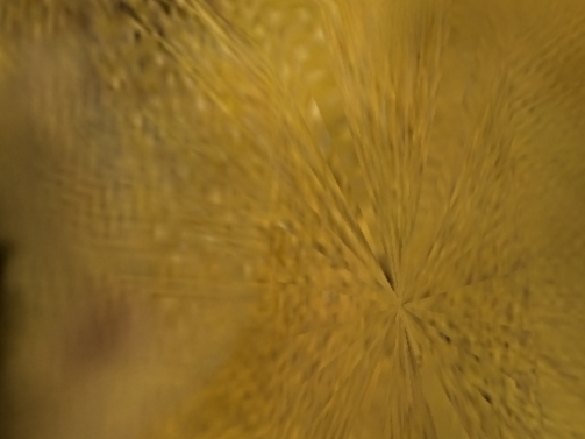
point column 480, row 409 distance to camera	76 mm
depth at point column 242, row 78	89 mm
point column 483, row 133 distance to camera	85 mm
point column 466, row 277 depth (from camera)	80 mm
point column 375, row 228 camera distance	82 mm
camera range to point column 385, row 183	84 mm
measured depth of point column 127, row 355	80 mm
